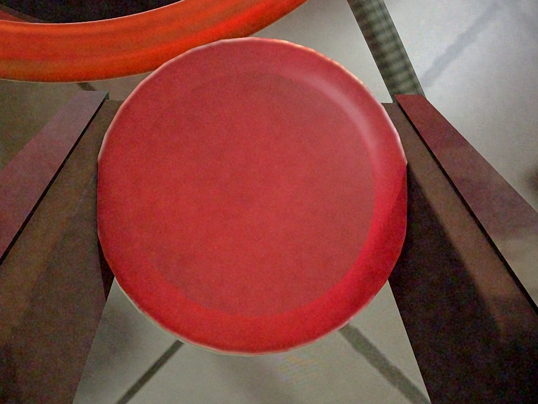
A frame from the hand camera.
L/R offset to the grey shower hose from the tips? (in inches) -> right: 1.8 in
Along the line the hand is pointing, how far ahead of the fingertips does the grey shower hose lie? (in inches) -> about 6.6 in
